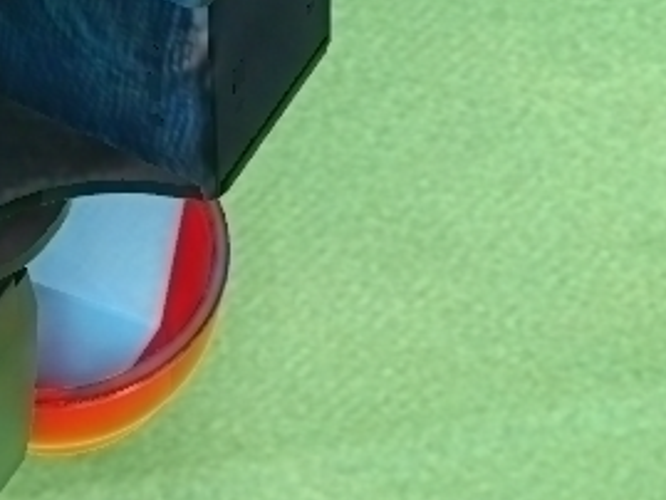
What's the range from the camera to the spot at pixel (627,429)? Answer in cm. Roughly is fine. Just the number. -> 50
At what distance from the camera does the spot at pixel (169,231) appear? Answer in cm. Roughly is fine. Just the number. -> 46
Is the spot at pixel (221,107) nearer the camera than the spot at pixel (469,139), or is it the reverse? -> spot at pixel (221,107)
